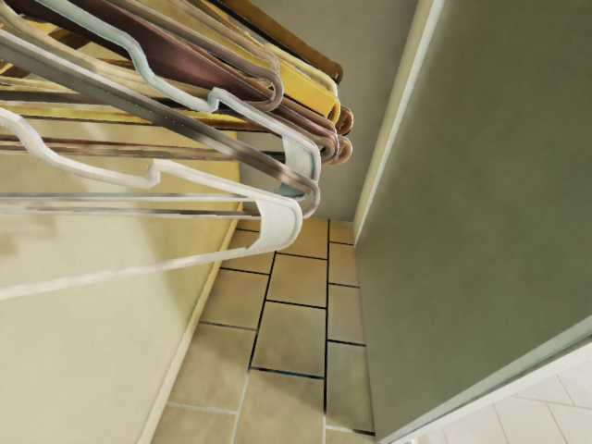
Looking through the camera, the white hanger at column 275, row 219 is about 16.0 cm away.
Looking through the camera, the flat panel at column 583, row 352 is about 36.0 cm away.
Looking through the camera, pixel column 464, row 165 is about 59.8 cm away.
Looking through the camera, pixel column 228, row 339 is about 111.5 cm away.
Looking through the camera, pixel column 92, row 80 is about 13.3 cm away.
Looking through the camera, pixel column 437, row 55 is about 81.0 cm away.
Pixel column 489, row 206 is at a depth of 50.1 cm.
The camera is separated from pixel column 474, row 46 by 62.4 cm.
